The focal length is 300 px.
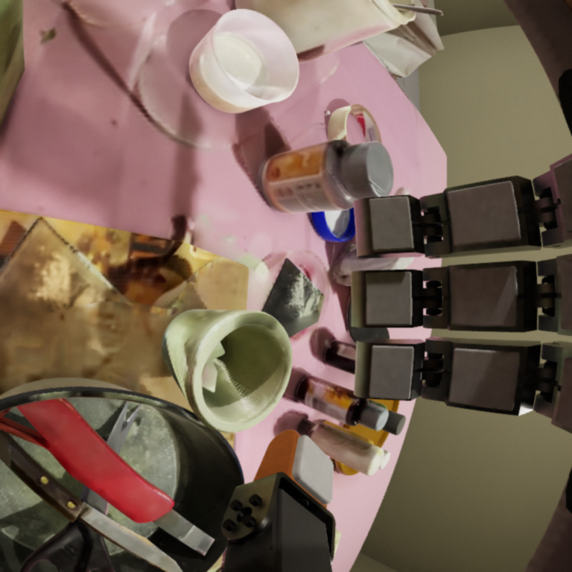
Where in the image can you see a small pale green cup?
(264, 366)

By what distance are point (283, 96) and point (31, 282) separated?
222mm

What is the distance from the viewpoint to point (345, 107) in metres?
0.298

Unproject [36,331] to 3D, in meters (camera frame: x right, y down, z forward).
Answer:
(-0.153, 0.028, 0.136)

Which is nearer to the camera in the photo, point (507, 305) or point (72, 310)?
point (507, 305)

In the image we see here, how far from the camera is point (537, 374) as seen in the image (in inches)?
3.73

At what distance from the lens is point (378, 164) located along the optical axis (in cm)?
19.3

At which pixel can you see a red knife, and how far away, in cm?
(116, 481), 14.3 cm

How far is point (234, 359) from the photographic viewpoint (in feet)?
0.716

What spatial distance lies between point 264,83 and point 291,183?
10.5 centimetres

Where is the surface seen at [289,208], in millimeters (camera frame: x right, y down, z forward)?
(3, -67, 249)

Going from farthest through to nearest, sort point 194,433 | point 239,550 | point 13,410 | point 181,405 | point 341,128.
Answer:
point 341,128, point 181,405, point 194,433, point 13,410, point 239,550

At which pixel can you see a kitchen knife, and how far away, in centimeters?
[21, 461], 10.9 centimeters

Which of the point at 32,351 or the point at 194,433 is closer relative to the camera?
the point at 32,351

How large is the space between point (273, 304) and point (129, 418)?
15.9 centimetres

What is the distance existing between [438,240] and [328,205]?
103mm

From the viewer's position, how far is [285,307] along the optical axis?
287mm

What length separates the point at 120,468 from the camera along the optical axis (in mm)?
148

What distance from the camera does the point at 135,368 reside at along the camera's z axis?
188mm

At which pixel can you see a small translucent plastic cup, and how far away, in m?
(223,73), 0.161 m

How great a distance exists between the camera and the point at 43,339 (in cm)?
14.0
